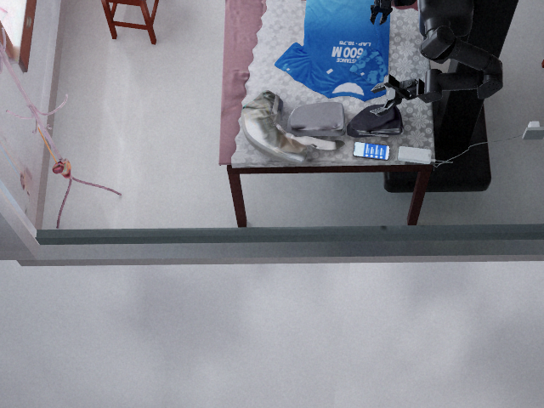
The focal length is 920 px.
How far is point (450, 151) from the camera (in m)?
4.942
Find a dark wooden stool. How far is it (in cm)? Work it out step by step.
Location: (146, 17)
Edge pixels: (107, 22), (153, 22)
Apparent span = 153 - 107 = 46 px
True span ~ 27.9 cm
Depth = focal length * true span / apparent span = 920 * 27.9 / 46 = 558.0 cm
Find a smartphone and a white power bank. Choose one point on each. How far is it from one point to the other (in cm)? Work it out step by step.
Smartphone: at (376, 151), depth ~ 428.8 cm
White power bank: at (418, 155), depth ~ 425.2 cm
Offset in the image plane ~ 18.9 cm
Depth offset = 428.8 - 425.2 = 3.6 cm
Total distance = sqrt(offset in the image plane**2 + depth offset**2) = sqrt(18.9**2 + 3.6**2) = 19.2 cm
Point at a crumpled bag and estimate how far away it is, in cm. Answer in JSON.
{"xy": [266, 108], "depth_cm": 432.7}
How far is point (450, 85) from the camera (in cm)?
393.7
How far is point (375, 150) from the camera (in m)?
4.292
